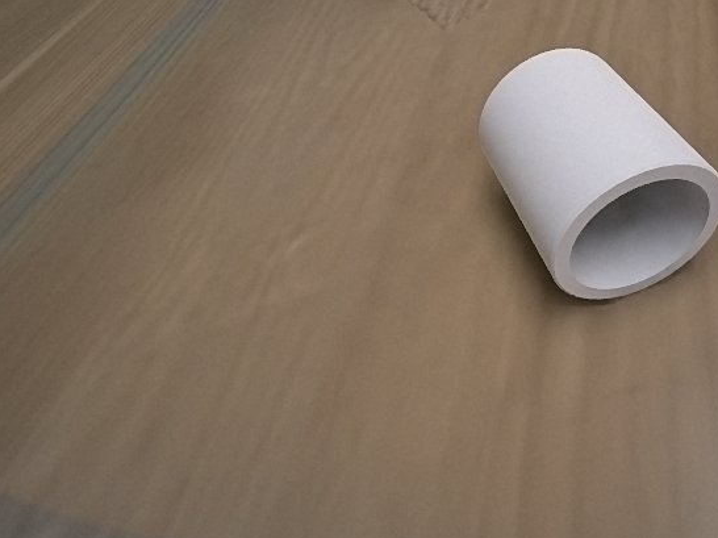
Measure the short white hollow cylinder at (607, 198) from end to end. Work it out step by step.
Actual span: about 5.1 cm
Opposite edges: (495, 86), (677, 268)
Span in the image = sqrt((677 - 495)^2 + (268 - 86)^2) = 257 px
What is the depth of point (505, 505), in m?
0.09
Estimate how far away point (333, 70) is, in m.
0.20
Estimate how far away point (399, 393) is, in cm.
11.1
